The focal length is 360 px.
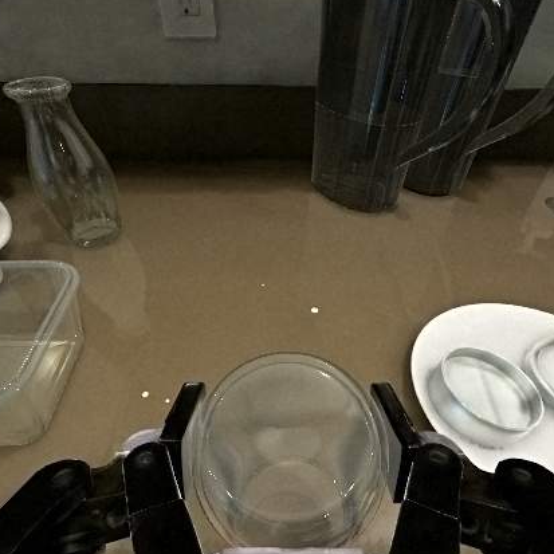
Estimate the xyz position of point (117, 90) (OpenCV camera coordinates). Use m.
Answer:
(-0.246, -0.278, 0.603)

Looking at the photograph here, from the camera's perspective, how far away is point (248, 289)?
38.5 centimetres

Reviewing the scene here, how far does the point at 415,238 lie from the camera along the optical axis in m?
0.470

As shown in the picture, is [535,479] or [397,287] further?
[397,287]

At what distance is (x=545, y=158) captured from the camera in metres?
0.680

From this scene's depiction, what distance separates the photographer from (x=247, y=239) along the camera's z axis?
0.462 m

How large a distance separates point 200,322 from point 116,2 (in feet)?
1.601

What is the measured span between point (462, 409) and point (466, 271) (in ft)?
0.748

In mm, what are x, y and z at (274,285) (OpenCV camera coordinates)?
(-2, 14, 391)

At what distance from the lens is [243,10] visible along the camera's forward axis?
22.14 inches

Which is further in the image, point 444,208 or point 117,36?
point 117,36

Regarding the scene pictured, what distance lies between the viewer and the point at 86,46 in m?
0.582

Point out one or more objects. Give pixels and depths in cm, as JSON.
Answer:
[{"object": "tumbler", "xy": [297, 472], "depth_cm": 9.2}, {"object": "clear food container", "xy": [0, 323], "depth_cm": 31.4}, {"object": "water pitcher", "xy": [381, 23], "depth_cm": 39.6}]

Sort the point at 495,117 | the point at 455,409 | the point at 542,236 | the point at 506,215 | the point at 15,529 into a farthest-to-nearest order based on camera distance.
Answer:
the point at 495,117 → the point at 506,215 → the point at 542,236 → the point at 455,409 → the point at 15,529

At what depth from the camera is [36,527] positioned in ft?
0.227

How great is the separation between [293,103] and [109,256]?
1.263ft

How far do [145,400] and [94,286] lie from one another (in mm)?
167

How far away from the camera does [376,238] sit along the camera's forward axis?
1.537 ft
